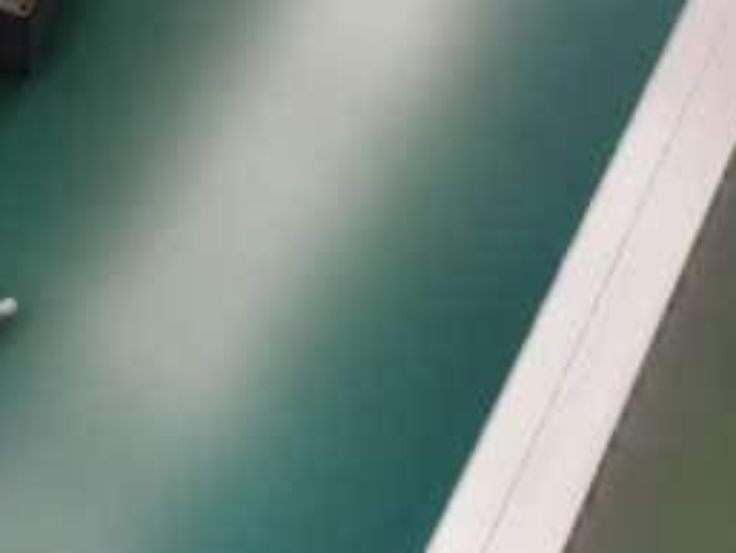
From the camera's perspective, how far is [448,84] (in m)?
0.569

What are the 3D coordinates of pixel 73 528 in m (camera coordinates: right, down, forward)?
(-0.093, 0.080, 0.459)

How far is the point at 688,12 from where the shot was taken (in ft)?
1.933

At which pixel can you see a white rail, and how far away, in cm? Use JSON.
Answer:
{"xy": [617, 322], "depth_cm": 51.7}

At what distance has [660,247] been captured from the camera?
535 millimetres

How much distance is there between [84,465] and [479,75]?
0.219 meters

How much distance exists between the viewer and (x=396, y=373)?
0.509m

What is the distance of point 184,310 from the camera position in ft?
1.646

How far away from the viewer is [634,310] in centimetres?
52.1

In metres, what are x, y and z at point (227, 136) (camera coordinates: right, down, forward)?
(-0.051, -0.051, 0.538)

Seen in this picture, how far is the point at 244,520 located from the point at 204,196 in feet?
0.395

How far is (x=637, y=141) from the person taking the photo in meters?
0.555

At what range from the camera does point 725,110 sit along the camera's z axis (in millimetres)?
570

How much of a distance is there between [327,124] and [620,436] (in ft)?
0.504
